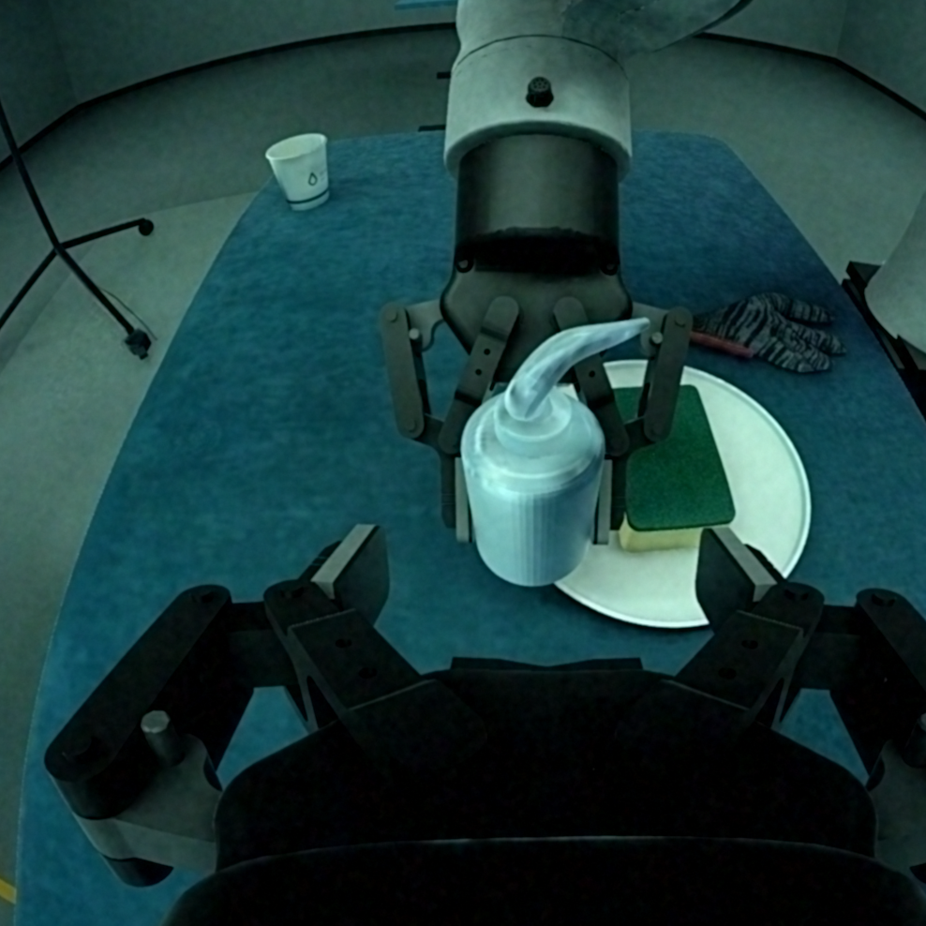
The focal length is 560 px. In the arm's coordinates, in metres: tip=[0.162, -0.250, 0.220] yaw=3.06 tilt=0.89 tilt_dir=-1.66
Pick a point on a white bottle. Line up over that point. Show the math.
White bottle: at (541, 507)
Going straight down, the gripper lands at: (533, 682)
Error right in the image ≈ 0.000 m
Error up in the image ≈ 0.032 m
Image right, in the arm's axes = (cos(yaw), sin(yaw)) = (cos(3.06), sin(3.06)) = (-0.997, 0.082)
Image up, in the arm's axes = (-sin(yaw), cos(yaw)) = (-0.082, -0.997)
Move = error right × image right + error up × image up = 0.000 × (-0.997, 0.082) + 0.032 × (-0.082, -0.997) = (-0.003, -0.032) m
Goal = tip + move = (0.162, -0.250) + (-0.003, -0.032) = (0.159, -0.282) m
Distance to move = √((-0.003)² + (-0.032)²) = 0.032 m
Lined up before moving (within 0.02 m)? 0.032 ≥ 0.02, so no
